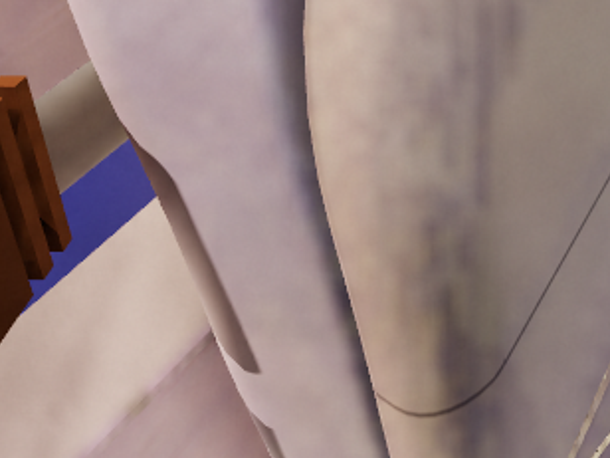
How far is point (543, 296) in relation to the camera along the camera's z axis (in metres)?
0.06

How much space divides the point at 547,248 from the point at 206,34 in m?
0.03

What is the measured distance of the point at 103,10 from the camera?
4.1cm

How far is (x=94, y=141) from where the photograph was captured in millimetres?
169

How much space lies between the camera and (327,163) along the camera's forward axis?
0.04 m

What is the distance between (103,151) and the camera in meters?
0.17

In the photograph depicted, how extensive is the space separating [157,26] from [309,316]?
0.03 meters

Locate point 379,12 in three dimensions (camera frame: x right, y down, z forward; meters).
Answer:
(0.003, -0.009, 0.034)

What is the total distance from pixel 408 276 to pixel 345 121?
0.040 ft

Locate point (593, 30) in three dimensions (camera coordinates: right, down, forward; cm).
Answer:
(1.6, -1.1, 4.5)

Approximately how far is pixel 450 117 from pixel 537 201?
16 mm

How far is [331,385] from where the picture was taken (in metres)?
0.07

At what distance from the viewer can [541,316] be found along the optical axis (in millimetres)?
65

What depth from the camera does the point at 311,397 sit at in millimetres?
72

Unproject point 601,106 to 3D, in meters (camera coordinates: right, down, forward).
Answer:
(0.019, -0.008, 0.052)

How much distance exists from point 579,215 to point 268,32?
0.107ft

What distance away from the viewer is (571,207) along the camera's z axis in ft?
0.19
